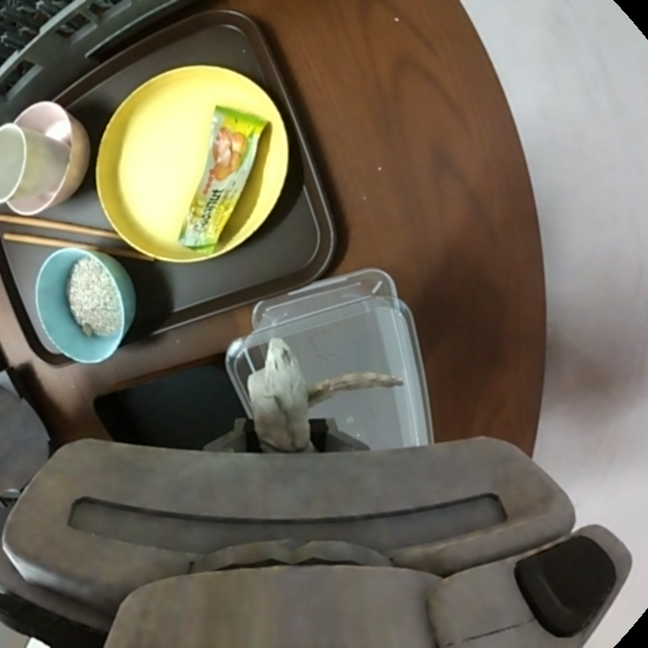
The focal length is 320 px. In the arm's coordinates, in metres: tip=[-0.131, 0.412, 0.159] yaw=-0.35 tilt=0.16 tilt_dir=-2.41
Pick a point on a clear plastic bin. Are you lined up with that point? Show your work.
Clear plastic bin: pixel (302, 314)
Going straight down, the gripper lands at: (294, 332)
Offset right in the picture ≈ 0.008 m
Offset up in the picture ≈ 0.037 m
Picture right, in the arm's axes = (cos(yaw), sin(yaw)) = (cos(-0.35), sin(-0.35)) = (0.939, -0.343)
Picture up, in the arm's axes = (-sin(yaw), cos(yaw)) = (0.343, 0.939)
Move = offset right × picture right + offset up × picture up = 0.008 × (0.939, -0.343) + 0.037 × (0.343, 0.939) = (0.020, 0.032) m
New position = tip + move = (-0.131, 0.412) + (0.020, 0.032) = (-0.111, 0.444) m
Distance to move = √(0.020² + 0.032²) = 0.038 m
Lined up (within 0.02 m)? 0.038 ≥ 0.02, so no
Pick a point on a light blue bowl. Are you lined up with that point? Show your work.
Light blue bowl: pixel (54, 287)
Going straight down, the gripper lands at: (294, 332)
Offset right in the picture ≈ -0.263 m
Offset up in the picture ≈ 0.052 m
Picture right, in the arm's axes = (cos(yaw), sin(yaw)) = (cos(-0.35), sin(-0.35)) = (0.939, -0.343)
Picture up, in the arm's axes = (-sin(yaw), cos(yaw)) = (0.343, 0.939)
Move = offset right × picture right + offset up × picture up = -0.263 × (0.939, -0.343) + 0.052 × (0.343, 0.939) = (-0.229, 0.139) m
New position = tip + move = (-0.131, 0.412) + (-0.229, 0.139) = (-0.360, 0.551) m
Distance to move = √((-0.229)² + 0.139²) = 0.268 m
Lined up (within 0.02 m)? 0.268 ≥ 0.02, so no
